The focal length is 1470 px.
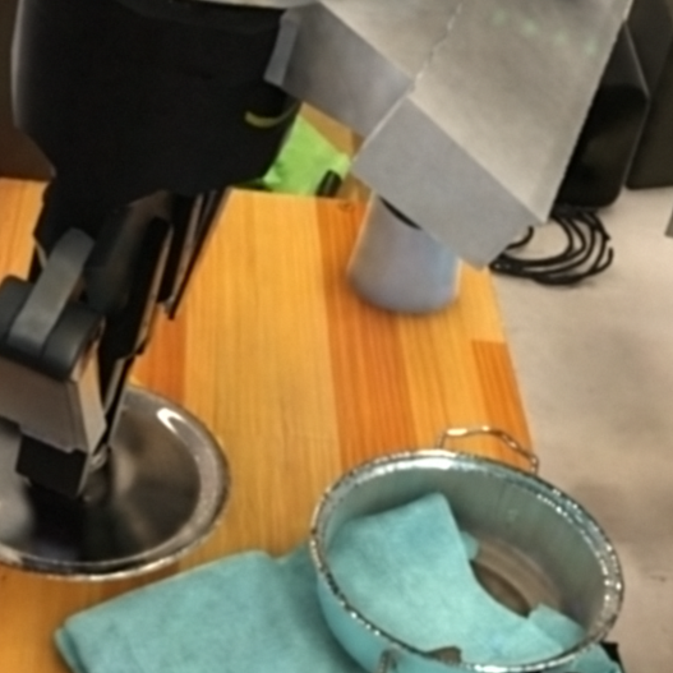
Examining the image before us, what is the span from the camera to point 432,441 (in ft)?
1.871

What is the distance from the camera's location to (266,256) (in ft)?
2.160

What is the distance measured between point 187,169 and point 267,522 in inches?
7.57

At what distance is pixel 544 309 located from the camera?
1722 mm

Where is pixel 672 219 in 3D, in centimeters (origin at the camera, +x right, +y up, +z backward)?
(17.6, 6.0, -80.6)

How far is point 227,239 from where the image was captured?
665 millimetres

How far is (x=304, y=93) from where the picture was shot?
0.343 metres

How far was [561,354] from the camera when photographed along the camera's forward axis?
1.654 meters

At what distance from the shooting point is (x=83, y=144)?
0.352 m

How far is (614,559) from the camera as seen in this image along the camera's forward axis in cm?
47.3

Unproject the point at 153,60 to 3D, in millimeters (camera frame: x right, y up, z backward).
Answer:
(-41, 61, -338)
